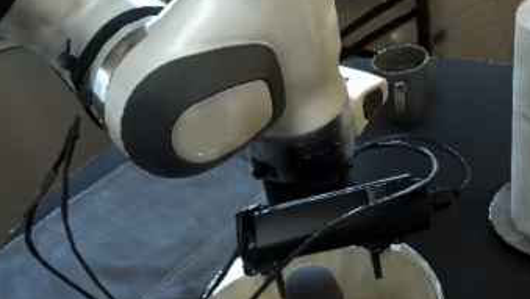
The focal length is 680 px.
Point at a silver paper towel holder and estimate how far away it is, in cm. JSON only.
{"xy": [526, 251], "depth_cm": 81.2}
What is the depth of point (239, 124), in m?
0.433
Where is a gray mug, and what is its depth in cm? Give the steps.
Location: (415, 104)
Edges: (401, 45), (401, 128)
Size in the image = 128 - 45 = 83 px
Physical size: about 13.2 cm
Distance from the camera = focal length * physical size / size in the image = 680 * 13.2 / 83 = 108.1 cm
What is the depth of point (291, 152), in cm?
49.7
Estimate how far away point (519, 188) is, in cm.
80.6
